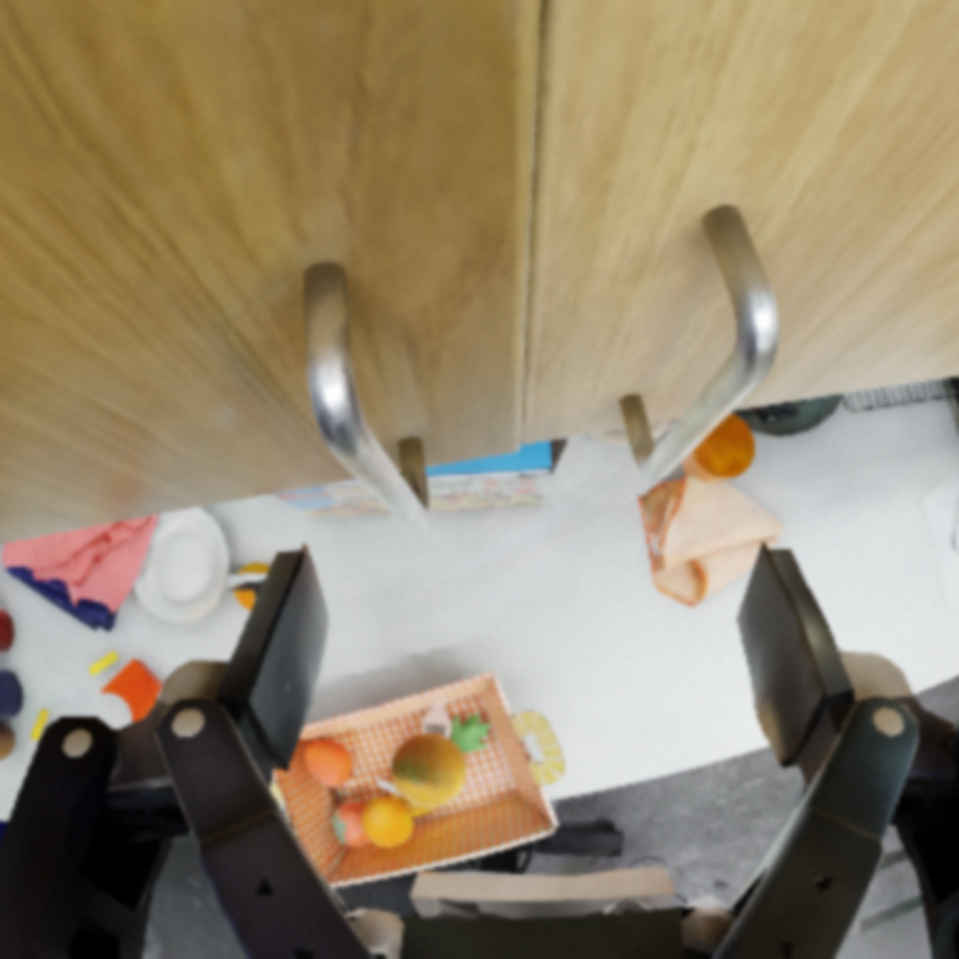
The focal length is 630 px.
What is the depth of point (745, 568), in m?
0.723
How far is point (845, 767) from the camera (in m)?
0.070
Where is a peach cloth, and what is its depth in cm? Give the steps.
Location: (688, 540)
Opposite edges: (652, 488), (740, 576)
Span in the image = sqrt((740 - 652)**2 + (576 - 488)**2) = 124 px
Real span ~ 15.3 cm
Distance = focal length * real span / span in the image = 630 * 15.3 / 124 = 77.7 cm
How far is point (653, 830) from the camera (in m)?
1.445
